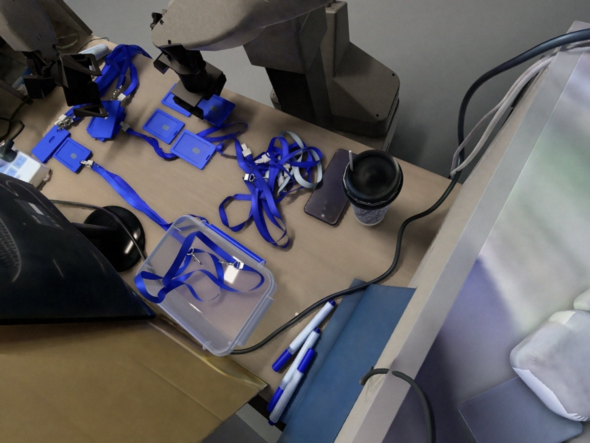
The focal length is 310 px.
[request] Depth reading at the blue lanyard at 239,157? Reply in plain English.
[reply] Depth: 72.6 cm.
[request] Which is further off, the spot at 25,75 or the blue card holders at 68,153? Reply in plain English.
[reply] The blue card holders at 68,153.
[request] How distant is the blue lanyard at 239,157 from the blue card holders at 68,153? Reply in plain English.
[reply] Looks like 51.5 cm.
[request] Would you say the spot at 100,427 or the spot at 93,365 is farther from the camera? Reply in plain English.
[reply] Looks like the spot at 93,365.
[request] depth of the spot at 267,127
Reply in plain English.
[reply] The spot at 267,127 sits about 75.1 cm away.
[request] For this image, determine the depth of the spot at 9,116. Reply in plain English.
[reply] 97.7 cm.
